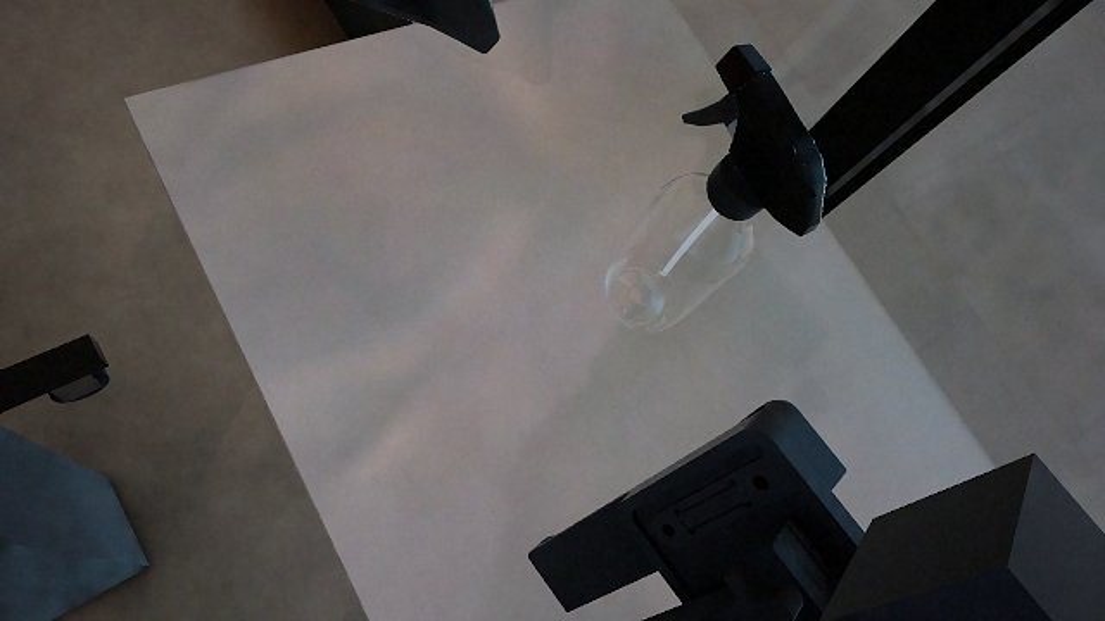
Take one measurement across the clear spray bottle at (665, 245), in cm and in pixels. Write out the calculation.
Actual size ≈ 5.8 cm
Endpoints: (639, 219), (712, 293)
Size in the image = √((712 − 639)² + (293 − 219)²) = 104 px
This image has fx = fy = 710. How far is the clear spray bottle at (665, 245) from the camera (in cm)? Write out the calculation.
Distance = focal length × actual size ÷ size in the image = 710 × 5.8 ÷ 104 = 39.6 cm
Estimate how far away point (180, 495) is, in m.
1.023
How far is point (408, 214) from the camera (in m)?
0.458
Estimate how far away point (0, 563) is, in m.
0.611
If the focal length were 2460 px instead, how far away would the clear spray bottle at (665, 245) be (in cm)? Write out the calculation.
Distance = focal length × actual size ÷ size in the image = 2460 × 5.8 ÷ 104 = 137.2 cm
